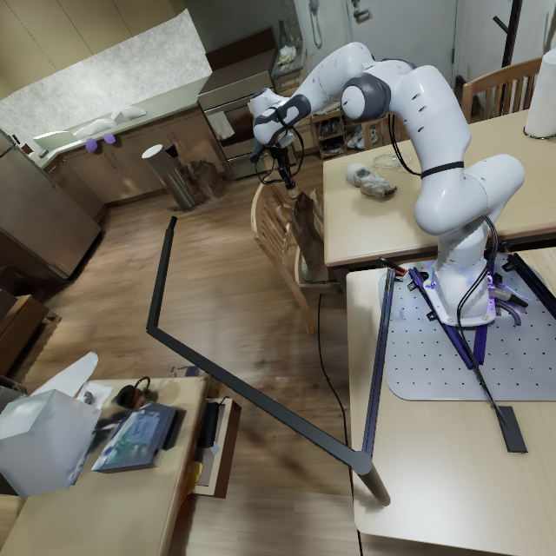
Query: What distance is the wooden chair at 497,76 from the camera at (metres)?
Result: It's about 1.55 meters away.
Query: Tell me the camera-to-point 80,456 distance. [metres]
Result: That's 1.42 meters.
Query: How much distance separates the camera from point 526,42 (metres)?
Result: It's about 1.95 meters away.
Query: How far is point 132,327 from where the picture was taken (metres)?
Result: Looks like 2.54 meters.
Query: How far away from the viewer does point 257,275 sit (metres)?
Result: Roughly 2.45 meters from the viewpoint.
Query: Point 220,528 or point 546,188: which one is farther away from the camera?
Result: Point 220,528 is further away.
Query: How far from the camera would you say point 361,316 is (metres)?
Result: That's 1.05 meters.
